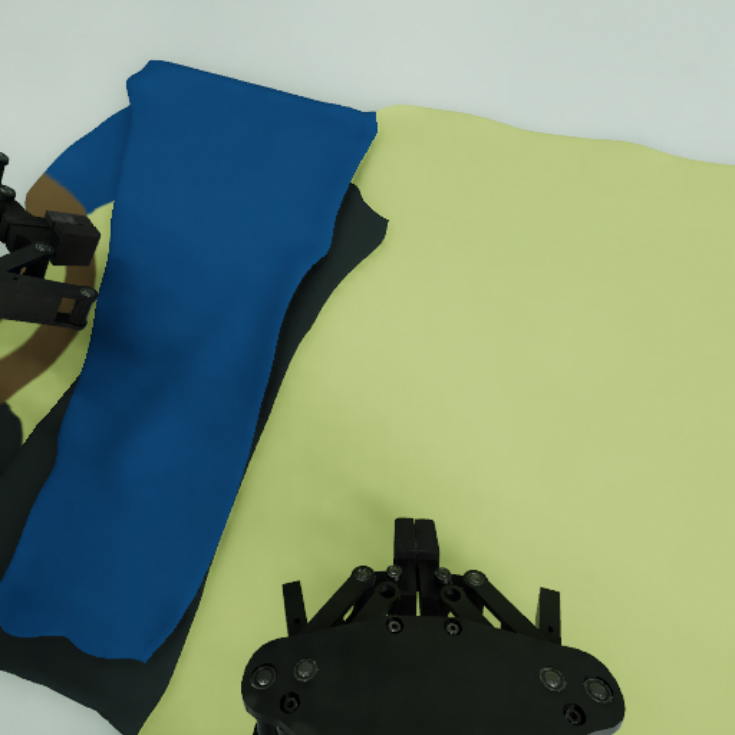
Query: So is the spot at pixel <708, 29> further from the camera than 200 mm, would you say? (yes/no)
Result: yes
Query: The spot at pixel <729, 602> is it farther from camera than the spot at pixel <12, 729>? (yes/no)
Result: no
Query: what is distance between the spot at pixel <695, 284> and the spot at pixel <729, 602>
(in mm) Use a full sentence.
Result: The straight-line distance between the spot at pixel <695, 284> and the spot at pixel <729, 602> is 145 mm.
